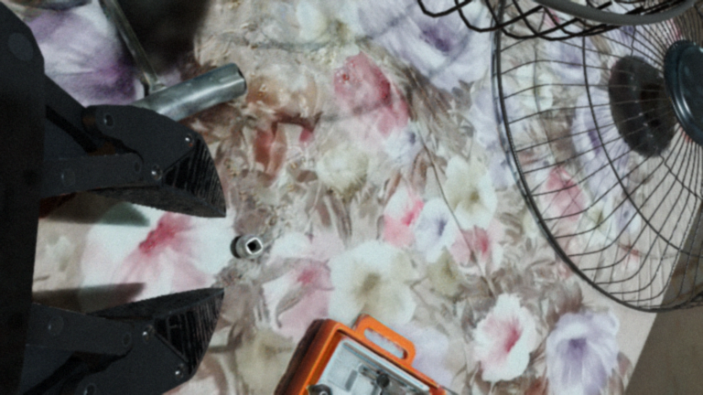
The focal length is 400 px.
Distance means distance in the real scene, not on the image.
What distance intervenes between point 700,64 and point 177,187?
0.585 meters

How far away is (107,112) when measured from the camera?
10.7 cm

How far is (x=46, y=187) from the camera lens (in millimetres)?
88

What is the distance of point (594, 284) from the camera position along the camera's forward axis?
0.437 m

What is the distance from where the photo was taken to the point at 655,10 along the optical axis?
184 mm

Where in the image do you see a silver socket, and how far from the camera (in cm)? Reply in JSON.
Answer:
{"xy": [242, 244], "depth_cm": 27.6}

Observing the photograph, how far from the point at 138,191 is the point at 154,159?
0.048 feet

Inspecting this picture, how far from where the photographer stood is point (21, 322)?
6.7 cm

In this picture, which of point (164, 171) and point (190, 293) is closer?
point (164, 171)

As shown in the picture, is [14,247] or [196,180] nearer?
[14,247]

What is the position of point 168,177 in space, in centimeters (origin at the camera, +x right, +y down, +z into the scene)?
(-6.3, -0.7, 13.8)

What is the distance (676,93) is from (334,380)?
1.540 feet

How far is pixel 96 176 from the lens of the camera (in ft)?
0.336

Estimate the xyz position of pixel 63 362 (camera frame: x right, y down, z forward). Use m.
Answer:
(-0.073, 0.042, 0.102)

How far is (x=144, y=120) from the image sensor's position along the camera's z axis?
0.402ft

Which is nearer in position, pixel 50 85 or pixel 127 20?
pixel 50 85

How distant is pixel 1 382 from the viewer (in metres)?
0.063
